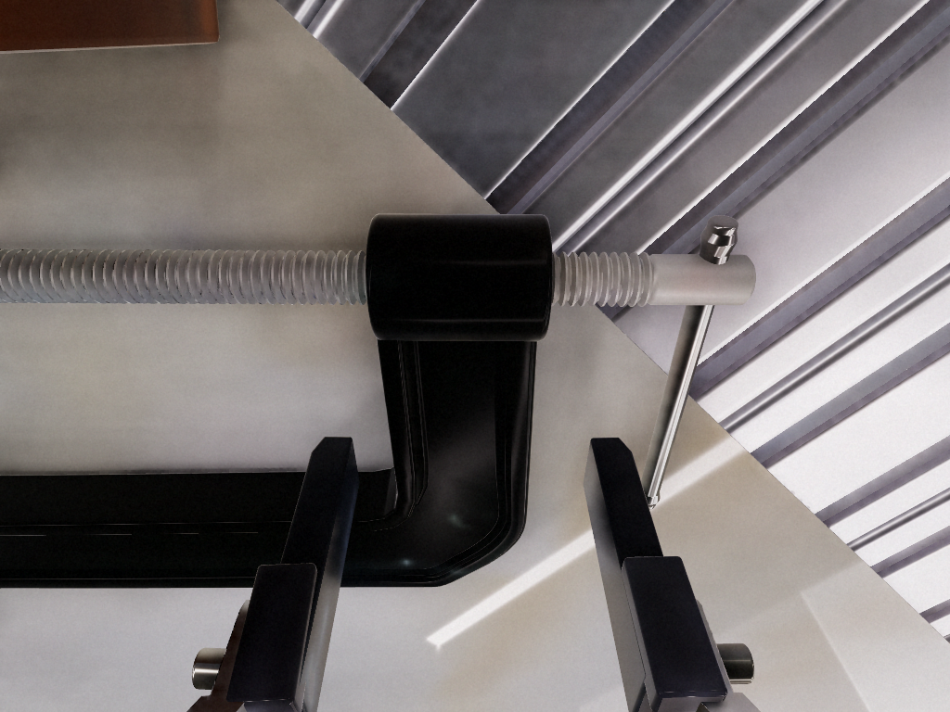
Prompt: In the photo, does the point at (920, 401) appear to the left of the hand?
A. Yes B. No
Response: B

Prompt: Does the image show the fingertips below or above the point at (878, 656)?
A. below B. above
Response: B

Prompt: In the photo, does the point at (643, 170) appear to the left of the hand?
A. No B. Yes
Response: A

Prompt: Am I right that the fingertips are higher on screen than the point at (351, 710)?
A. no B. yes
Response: B

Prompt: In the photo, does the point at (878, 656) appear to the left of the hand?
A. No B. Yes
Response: A

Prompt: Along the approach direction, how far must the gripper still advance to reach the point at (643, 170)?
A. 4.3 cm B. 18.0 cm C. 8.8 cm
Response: A

